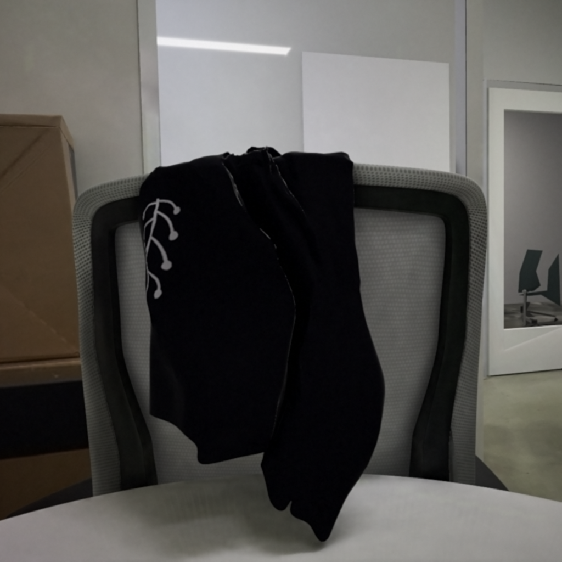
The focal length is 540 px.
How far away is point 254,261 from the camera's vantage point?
44.3cm

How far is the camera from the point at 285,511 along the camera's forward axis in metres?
0.519

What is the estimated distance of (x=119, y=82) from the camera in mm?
1540

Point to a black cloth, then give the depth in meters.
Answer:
(284, 364), 0.455 meters

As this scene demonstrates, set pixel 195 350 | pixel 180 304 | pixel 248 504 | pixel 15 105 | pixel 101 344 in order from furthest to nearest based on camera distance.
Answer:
pixel 15 105, pixel 101 344, pixel 248 504, pixel 180 304, pixel 195 350

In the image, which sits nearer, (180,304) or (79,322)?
(180,304)

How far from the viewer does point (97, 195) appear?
0.520m

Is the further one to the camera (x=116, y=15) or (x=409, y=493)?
(x=116, y=15)

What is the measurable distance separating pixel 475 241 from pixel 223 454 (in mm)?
322

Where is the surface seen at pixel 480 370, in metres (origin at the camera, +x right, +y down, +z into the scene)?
(0.709, 0.317, 1.915)

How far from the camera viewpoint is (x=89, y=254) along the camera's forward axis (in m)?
0.549

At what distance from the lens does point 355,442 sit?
0.455m

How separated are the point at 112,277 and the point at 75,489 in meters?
0.449

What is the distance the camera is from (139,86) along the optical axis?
5.100 ft

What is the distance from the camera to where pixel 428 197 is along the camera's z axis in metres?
0.515

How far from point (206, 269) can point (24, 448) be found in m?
0.904

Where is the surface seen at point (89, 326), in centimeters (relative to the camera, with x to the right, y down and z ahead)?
(-20.7, 4.9, 58.4)

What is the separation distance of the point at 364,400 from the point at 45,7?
4.944ft
